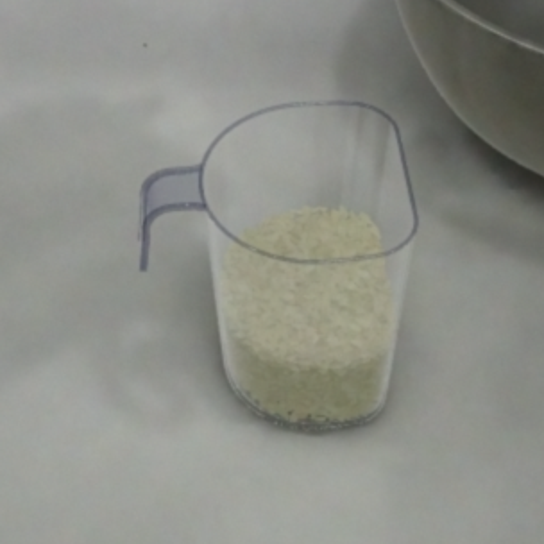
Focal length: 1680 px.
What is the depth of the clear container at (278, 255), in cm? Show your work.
Physical span: about 9.8 cm
Endpoints: (278, 106), (278, 424)
Span in the image = 424 - 106 = 318 px
Distance from the camera = focal length * physical span / span in the image = 1680 * 9.8 / 318 = 51.8 cm
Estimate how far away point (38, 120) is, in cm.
62.9
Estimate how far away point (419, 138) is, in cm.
62.4
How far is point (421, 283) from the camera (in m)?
0.57
